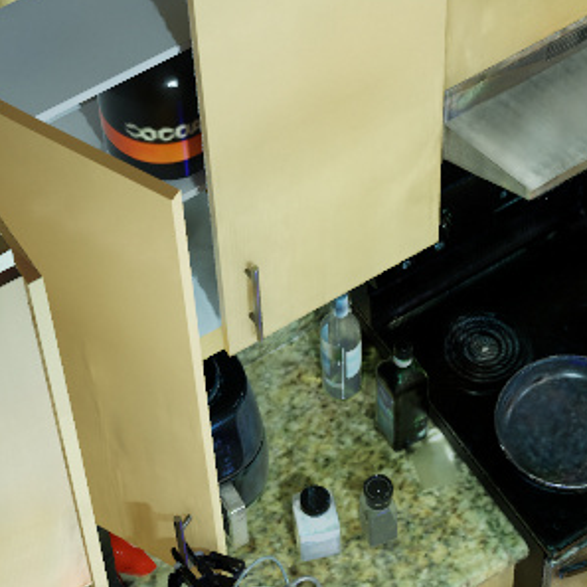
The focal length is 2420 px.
### what depth is the clear bottle near (336, 378) at
approx. 4.46m

### The dark green glass bottle near (406, 418) and point (139, 135): which one is nearer to the camera?
point (139, 135)

### Compute the depth of point (22, 218) in camera coordinates.
approx. 3.05m

